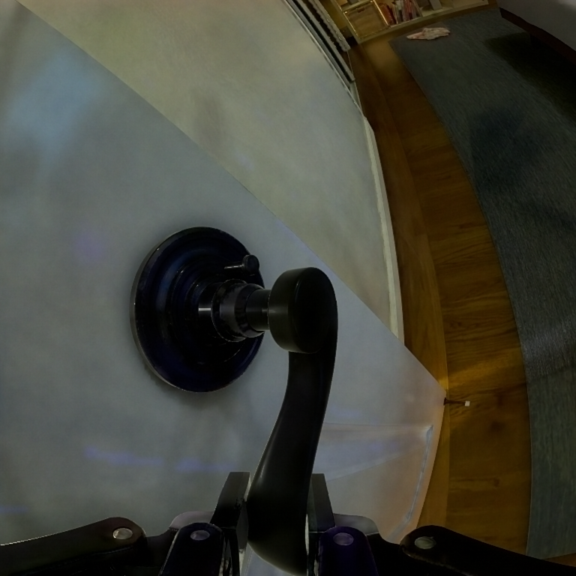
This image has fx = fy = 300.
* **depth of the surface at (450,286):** 92.2 centimeters
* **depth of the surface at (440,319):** 90.0 centimeters
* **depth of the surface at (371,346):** 25.7 centimeters
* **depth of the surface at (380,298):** 82.7 centimeters
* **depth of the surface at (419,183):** 116.5 centimeters
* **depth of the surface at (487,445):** 64.4 centimeters
